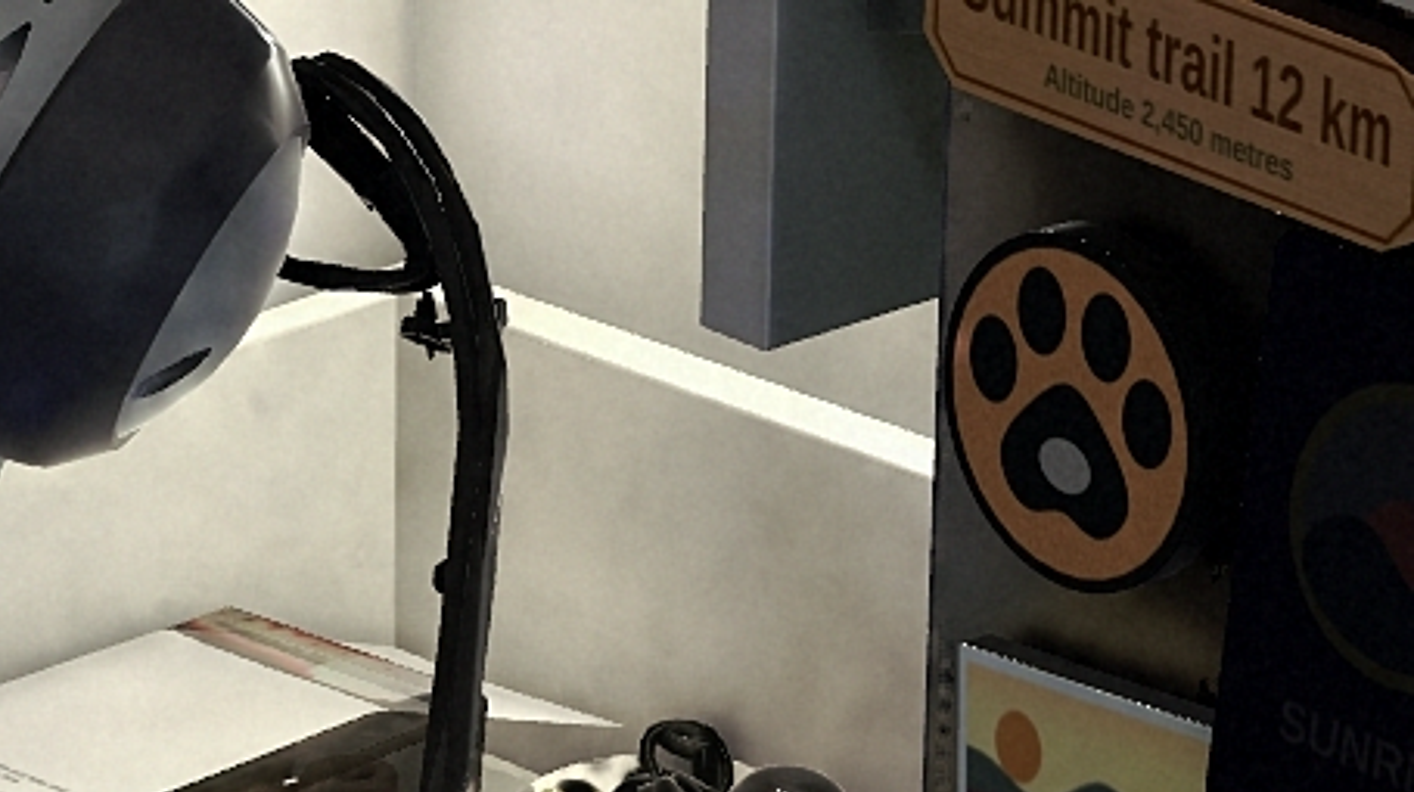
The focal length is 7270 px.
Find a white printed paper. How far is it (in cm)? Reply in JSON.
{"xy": [85, 771], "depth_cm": 220.8}
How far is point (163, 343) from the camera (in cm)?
138.4
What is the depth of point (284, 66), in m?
1.40
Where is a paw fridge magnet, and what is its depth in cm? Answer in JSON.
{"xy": [1120, 417], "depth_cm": 115.0}
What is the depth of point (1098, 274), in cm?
114.7
